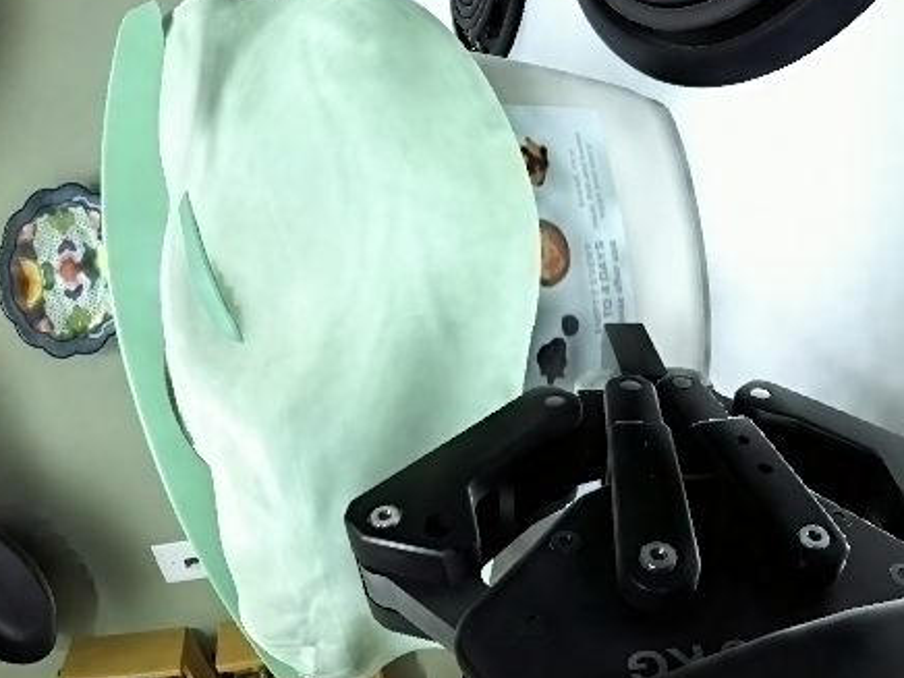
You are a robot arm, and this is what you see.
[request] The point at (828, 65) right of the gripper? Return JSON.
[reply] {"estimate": true}
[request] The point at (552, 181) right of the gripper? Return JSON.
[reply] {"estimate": false}
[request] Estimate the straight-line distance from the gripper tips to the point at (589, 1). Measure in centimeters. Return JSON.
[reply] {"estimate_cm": 18.9}
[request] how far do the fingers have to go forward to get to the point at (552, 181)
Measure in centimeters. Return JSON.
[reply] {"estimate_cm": 3.5}
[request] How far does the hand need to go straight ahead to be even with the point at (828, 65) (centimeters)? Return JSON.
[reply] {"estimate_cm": 0.6}
